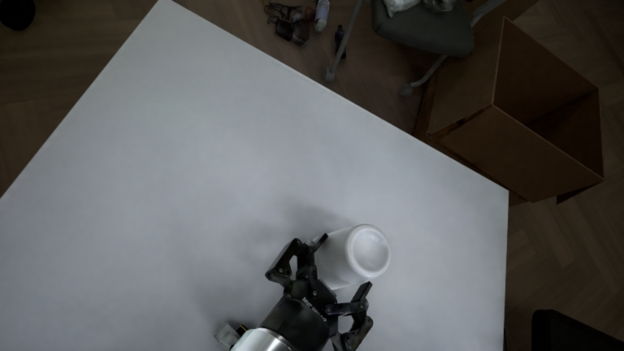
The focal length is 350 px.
Nearer to camera: the chair seen at (404, 31), or the bottle seen at (320, 23)? Tell me briefly.
It looks like the chair is nearer.
Could you work out the distance between the chair seen at (404, 31) and the bottle seen at (320, 23)? Tell me briefly.
51.5 centimeters or so.
Does pixel (176, 223) appear deeper in the image than pixel (486, 249)? Reply YES or NO.
NO.
Tell me how far into the scene pixel (113, 160) sits, measured from the camera. Tell me briefly.
48.8 centimeters.
From this vantage point, how far off is pixel (1, 48)? Tell me briefly.
Depth: 114.2 centimeters.
